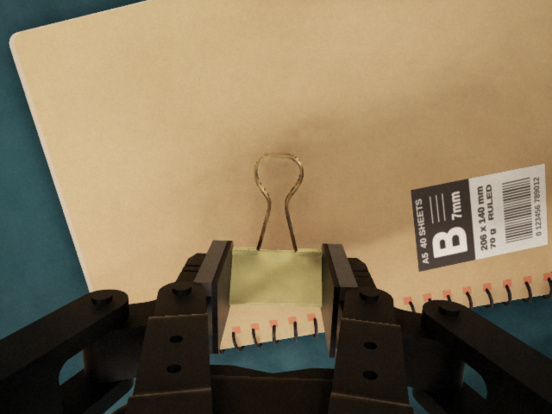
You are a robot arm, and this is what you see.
the gold binder clip at pixel column 247, row 286 camera distance: 6.0 in
camera-to-point at column 166, row 293 distance: 4.4 in
the point at column 156, row 157 z distance from camera: 7.1 in
